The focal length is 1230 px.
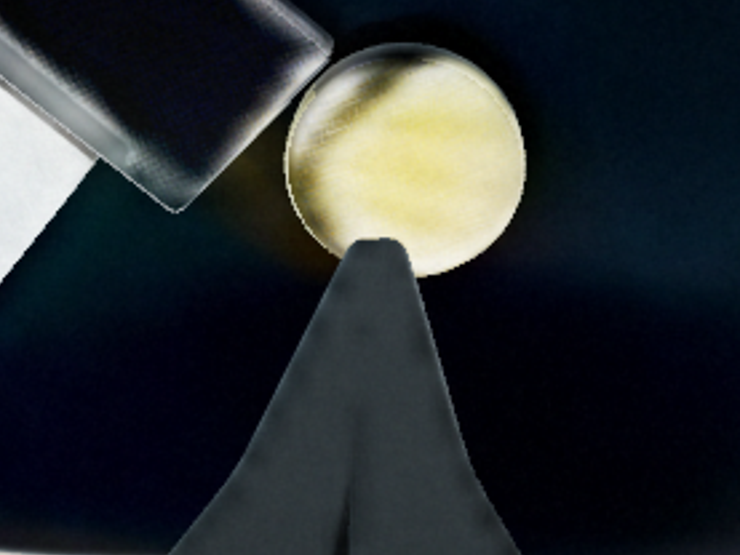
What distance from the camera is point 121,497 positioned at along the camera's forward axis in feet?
1.637

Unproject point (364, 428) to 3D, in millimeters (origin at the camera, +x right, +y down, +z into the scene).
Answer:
(0, 10, 85)

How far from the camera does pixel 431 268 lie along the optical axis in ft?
1.397

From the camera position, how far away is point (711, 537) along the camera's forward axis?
0.495 metres

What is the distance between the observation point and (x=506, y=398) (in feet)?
1.546

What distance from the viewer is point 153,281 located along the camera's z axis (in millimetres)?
457

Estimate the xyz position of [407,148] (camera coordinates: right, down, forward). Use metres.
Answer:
(0.013, -0.043, 0.407)

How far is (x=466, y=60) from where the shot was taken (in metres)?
0.408

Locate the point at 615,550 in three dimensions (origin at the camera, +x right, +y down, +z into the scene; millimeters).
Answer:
(99, 109, 499)

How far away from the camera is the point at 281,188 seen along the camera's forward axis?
438 millimetres

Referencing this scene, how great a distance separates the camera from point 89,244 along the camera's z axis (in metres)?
0.452

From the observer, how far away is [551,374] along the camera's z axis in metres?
0.466
